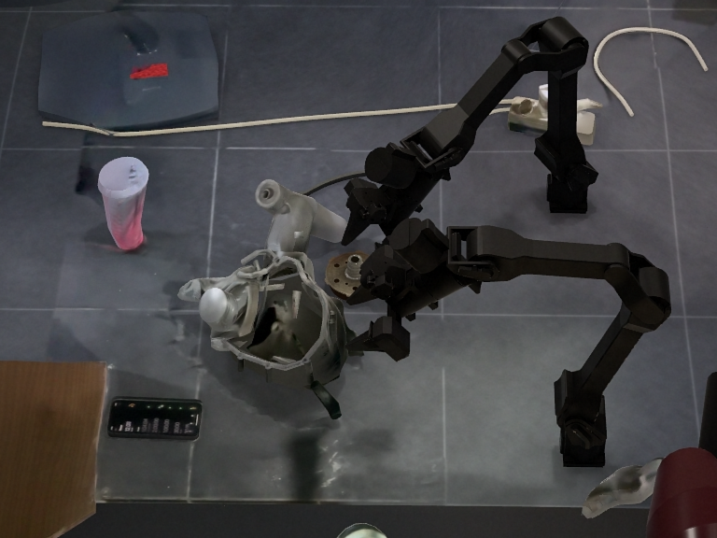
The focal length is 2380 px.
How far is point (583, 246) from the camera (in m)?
3.394
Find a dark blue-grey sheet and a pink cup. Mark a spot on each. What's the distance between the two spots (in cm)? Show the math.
Dark blue-grey sheet: pixel (119, 46), depth ~ 427.8 cm
Pink cup: pixel (123, 191), depth ~ 389.2 cm
Offset across the image ~ 27.6 cm
Depth offset = 427.8 - 389.2 = 38.6 cm
Total distance = sqrt(offset across the image**2 + depth offset**2) = sqrt(27.6**2 + 38.6**2) = 47.5 cm
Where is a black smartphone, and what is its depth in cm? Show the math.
Position in the image: (159, 418)
Opposite edges: (109, 416), (200, 420)
Apparent size = sqrt((200 - 109)**2 + (420 - 416)**2) = 91 px
Real size ~ 14.4 cm
Depth = focal length * real size / apparent size = 2380 * 14.4 / 91 = 376.6 cm
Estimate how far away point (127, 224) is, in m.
3.963
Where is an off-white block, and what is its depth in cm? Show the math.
Position in the image: (527, 118)
Opposite edges: (526, 132), (530, 99)
Apparent size = sqrt((530 - 526)**2 + (132 - 99)**2) = 33 px
Real size ~ 5.9 cm
Depth = focal length * real size / apparent size = 2380 * 5.9 / 33 = 425.5 cm
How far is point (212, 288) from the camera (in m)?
3.848
